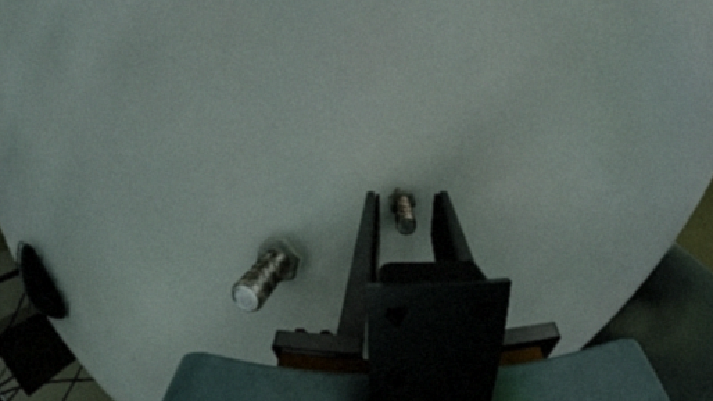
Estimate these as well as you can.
Is the spot at <225, 240> left or right of the gripper, and by how much in centimetres? Just the number. Positive means left.
13.3

The gripper must shift which way to line up with the spot at <576, 70>, left or right?
right

Would lining up on the spot at <529, 108> mean heading right? Yes or no?
yes

